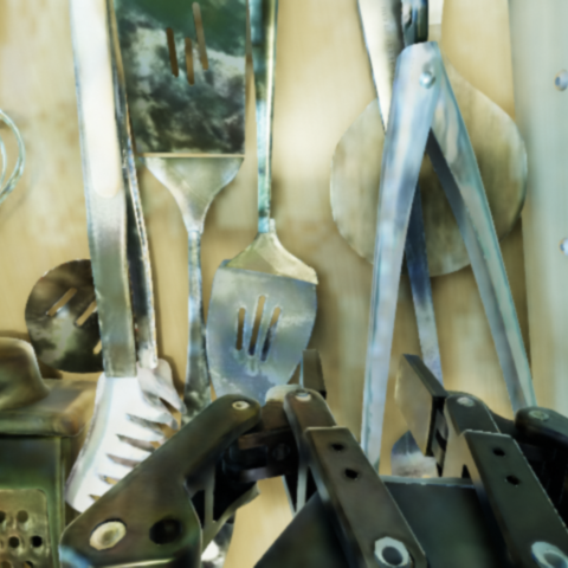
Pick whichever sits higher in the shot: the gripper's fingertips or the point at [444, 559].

the gripper's fingertips

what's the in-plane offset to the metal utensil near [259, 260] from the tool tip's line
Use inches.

left 1.7 inches, up 1.4 inches

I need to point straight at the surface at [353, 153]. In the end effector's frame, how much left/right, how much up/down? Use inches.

right 0.3 inches, up 3.6 inches

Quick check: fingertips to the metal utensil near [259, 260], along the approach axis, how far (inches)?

2.8 inches

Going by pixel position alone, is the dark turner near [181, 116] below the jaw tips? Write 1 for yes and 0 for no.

0

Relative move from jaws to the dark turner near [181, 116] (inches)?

left 3.1 inches, up 4.3 inches, forward 2.4 inches

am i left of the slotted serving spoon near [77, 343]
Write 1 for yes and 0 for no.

0

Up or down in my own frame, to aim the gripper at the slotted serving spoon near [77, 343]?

down

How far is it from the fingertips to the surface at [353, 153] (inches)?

4.5 inches

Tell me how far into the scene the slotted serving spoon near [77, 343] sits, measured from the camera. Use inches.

9.4 inches

